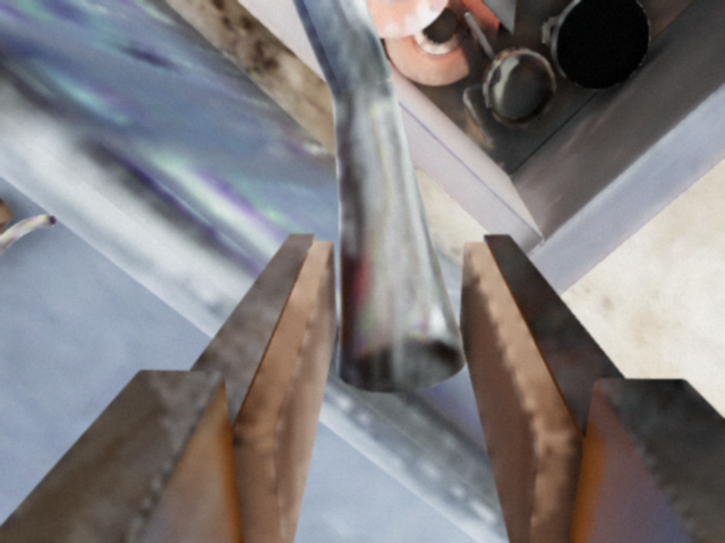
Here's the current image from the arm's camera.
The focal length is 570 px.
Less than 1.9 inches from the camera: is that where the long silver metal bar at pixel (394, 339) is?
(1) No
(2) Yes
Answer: (1) No
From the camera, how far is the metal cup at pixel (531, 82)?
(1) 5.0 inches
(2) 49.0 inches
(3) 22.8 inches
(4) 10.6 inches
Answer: (4) 10.6 inches
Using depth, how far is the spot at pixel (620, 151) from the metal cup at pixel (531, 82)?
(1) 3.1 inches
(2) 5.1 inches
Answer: (1) 3.1 inches
